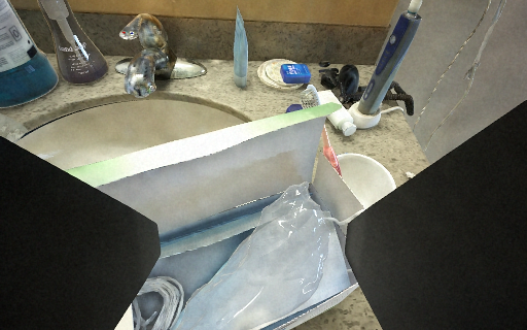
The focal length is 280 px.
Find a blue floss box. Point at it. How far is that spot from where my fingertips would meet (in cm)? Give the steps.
Where the fingertips would meet: at (252, 237), depth ~ 9.2 cm
Blue floss box: at (299, 75), depth ~ 50.2 cm
Forward = object depth - fingertip depth = 50.2 - 9.2 = 41.0 cm
Right of the fingertips ~ 6.7 cm
Down from the fingertips ~ -18.4 cm
Straight-line distance = sqrt(forward**2 + right**2 + down**2) = sqrt(41.0**2 + 6.7**2 + (-18.4)**2) = 45.4 cm
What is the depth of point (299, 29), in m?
0.516
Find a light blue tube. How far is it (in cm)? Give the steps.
Position in the image: (240, 42)
Edge pixels: (240, 16), (240, 77)
Apparent span = 77 - 16 = 61 px
True span ~ 9.6 cm
Depth = focal length * true span / apparent span = 280 * 9.6 / 61 = 44.1 cm
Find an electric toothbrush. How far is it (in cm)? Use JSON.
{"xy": [369, 98], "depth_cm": 42.9}
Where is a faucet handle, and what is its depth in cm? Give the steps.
Position in the image: (147, 37)
Edge pixels: (140, 43), (152, 15)
Apparent span = sqrt((152 - 140)**2 + (43 - 15)**2) = 30 px
True span ~ 5.0 cm
Depth = focal length * true span / apparent span = 280 * 5.0 / 30 = 46.7 cm
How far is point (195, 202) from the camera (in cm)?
21.2
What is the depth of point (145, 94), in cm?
39.5
